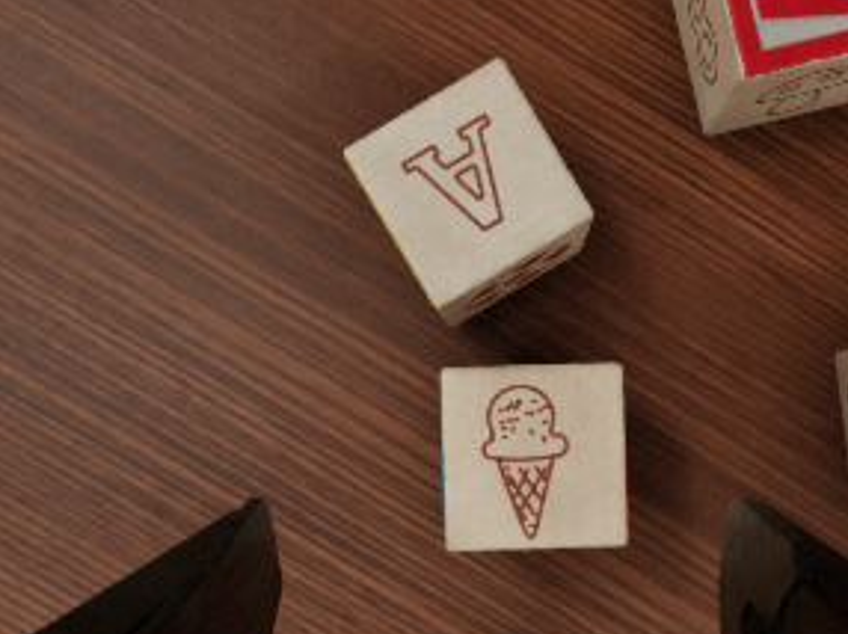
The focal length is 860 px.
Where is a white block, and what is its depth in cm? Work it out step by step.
Location: (532, 490)
Edges: (531, 364), (536, 548)
Size in the image = √((536 − 531)² + (548 − 364)²) = 184 px
Physical size ≈ 3.0 cm
Depth = focal length × physical size ÷ size in the image = 860 × 3.0 ÷ 184 = 14.0 cm
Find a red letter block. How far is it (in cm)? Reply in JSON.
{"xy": [799, 37], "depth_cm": 14.1}
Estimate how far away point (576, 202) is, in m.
0.138
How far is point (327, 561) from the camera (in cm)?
17.1
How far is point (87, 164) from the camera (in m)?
0.170
